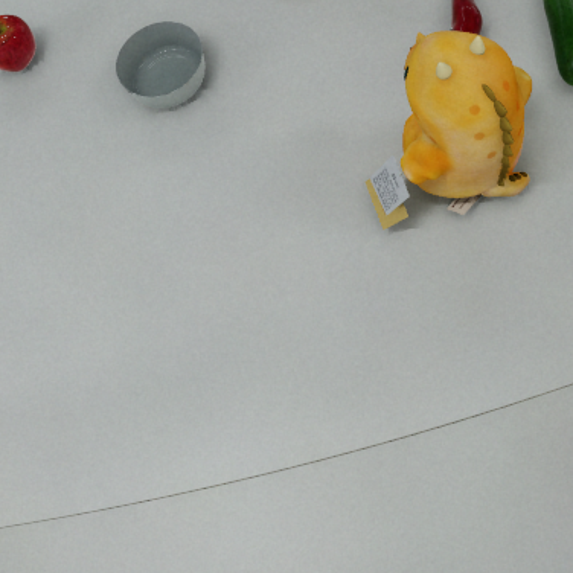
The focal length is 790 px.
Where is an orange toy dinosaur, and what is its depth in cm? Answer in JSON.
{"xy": [477, 87], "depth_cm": 72.6}
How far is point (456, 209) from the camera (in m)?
0.899
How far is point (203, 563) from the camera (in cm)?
78.1
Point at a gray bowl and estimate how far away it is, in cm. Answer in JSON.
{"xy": [169, 58], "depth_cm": 105.4}
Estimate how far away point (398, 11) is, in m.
1.036
